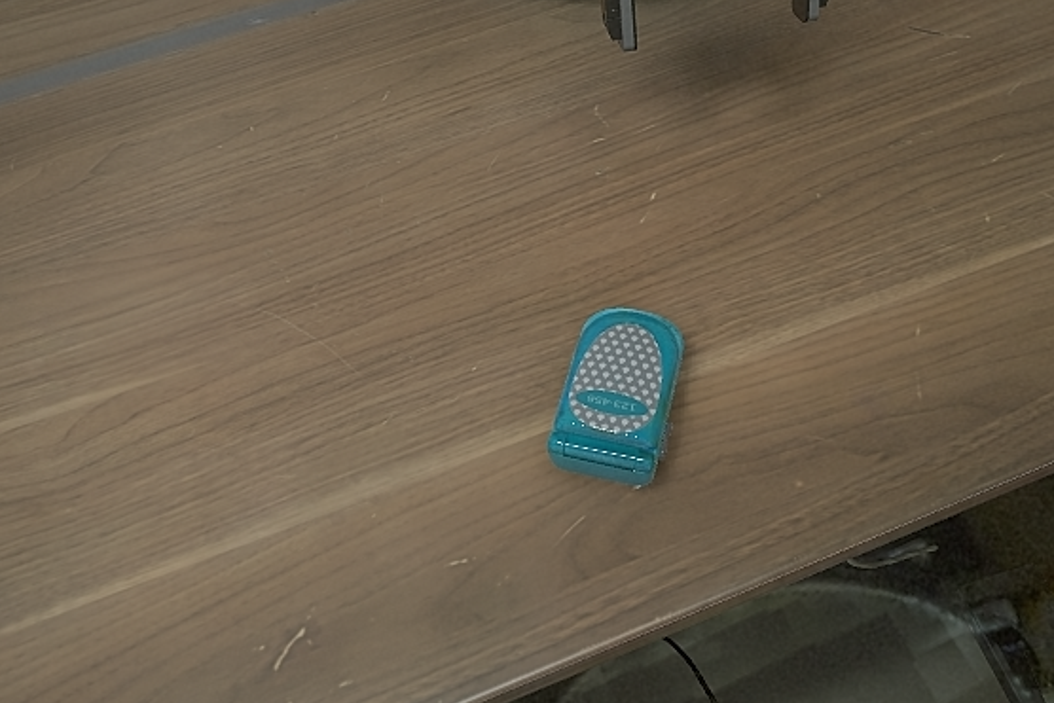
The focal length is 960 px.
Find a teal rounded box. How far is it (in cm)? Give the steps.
Location: (634, 436)
Opposite edges: (599, 479), (639, 311)
Span in pixels = √((639 - 599)² + (479 - 311)²) = 173 px
Actual span ≈ 8.6 cm
Distance = focal length · actual span / span in pixels = 960 · 8.6 / 173 = 47.7 cm
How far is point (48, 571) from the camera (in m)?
0.451
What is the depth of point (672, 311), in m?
0.513
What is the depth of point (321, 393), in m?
0.495
